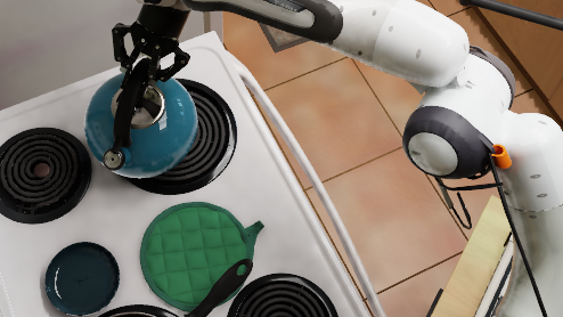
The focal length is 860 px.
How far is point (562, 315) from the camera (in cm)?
118.2
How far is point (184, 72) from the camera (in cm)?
170.9
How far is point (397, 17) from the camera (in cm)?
115.3
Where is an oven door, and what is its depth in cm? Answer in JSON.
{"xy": [320, 190], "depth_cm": 164.2}
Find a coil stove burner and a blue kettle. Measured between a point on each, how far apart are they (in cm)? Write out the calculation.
Coil stove burner: at (40, 169), depth ~ 157.7 cm
Blue kettle: at (180, 128), depth ~ 149.6 cm
Offset across the image ~ 27.6 cm
Depth offset = 157.7 - 149.6 = 8.1 cm
Total distance = sqrt(offset across the image**2 + depth offset**2) = sqrt(27.6**2 + 8.1**2) = 28.8 cm
